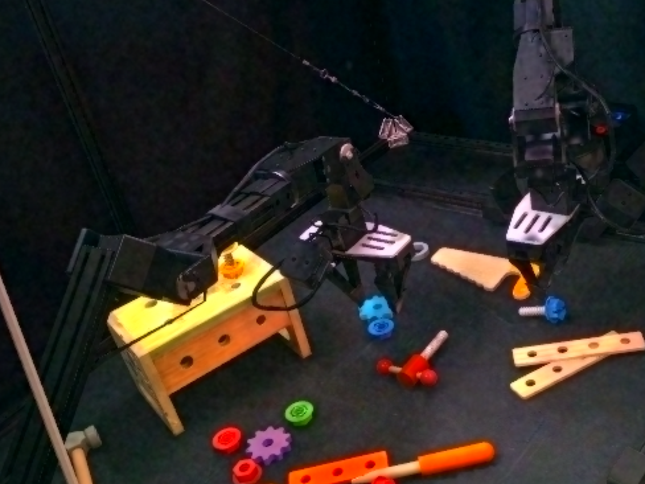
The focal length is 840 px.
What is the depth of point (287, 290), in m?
1.060
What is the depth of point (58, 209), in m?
1.139
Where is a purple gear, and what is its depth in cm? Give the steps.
Location: (270, 454)
Opposite edges: (247, 453), (290, 438)
Span in pixels = sqrt((290 - 247)**2 + (453 - 438)**2) = 46 px
Physical span ~ 5.2 cm
Distance from the camera = focal length * physical span / span in pixels = 840 * 5.2 / 46 = 95.0 cm
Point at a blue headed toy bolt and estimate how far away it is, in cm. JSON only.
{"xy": [553, 312], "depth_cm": 104.3}
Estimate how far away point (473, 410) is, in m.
0.960
